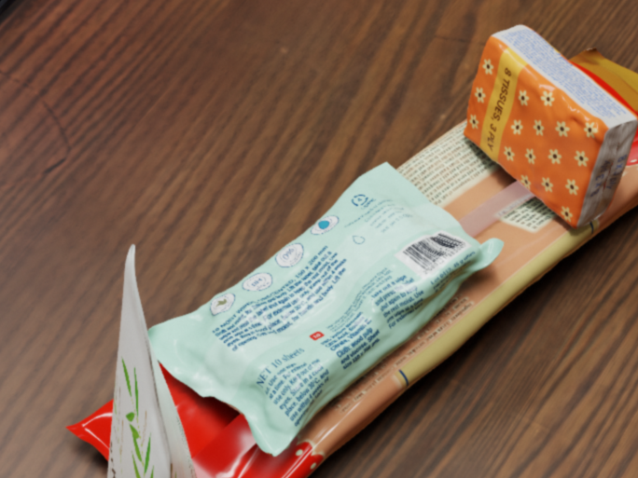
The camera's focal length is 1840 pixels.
Can you tell how far the orange tissue pack located at (535, 106) is from the camera?
A) 337 cm B) 721 cm C) 73 cm D) 157 cm
-> C
Based on this photo, what's the distance between the orange tissue pack located at (535, 106) and the green wet wipes packet located at (412, 265)?
A) 12 cm B) 18 cm C) 8 cm
-> C
the camera and the green wet wipes packet located at (412, 265) more than 200 cm apart?
A) Yes B) No
-> B
What depth does the camera see the surface at (45, 226) at?
A) 52 cm B) 34 cm C) 22 cm D) 80 cm
-> D
How far is the surface at (526, 397) away from the surface at (257, 149)?
A) 38 cm B) 17 cm C) 82 cm
-> B
Is the distance from the camera to the surface at (379, 251) greater than the distance to the surface at (625, 22)?
A) No B) Yes
-> A
Along the viewing direction, how far away is the surface at (631, 126)?
A) 22 cm B) 40 cm C) 72 cm
-> C
